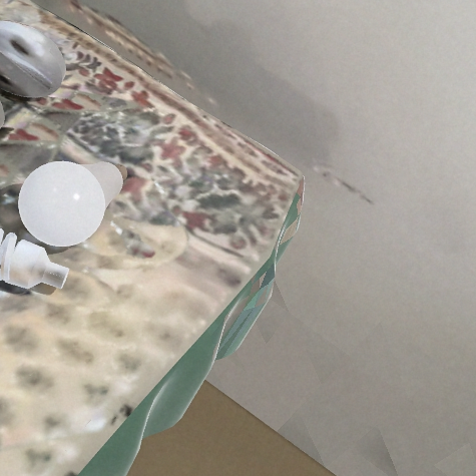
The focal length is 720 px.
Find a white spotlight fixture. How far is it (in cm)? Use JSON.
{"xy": [29, 66], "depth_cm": 82.7}
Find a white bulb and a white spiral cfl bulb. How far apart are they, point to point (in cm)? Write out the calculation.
White bulb: at (56, 200), depth ≈ 71.6 cm
White spiral cfl bulb: at (34, 259), depth ≈ 70.7 cm
Difference across the image ≈ 6.0 cm
Depth difference = 71.6 - 70.7 = 0.9 cm
Straight-line distance = √(difference across the image² + depth difference²) = √(6.0² + 0.9²) = 6.1 cm
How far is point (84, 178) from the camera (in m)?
0.737
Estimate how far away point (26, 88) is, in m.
0.859
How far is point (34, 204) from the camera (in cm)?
72.0
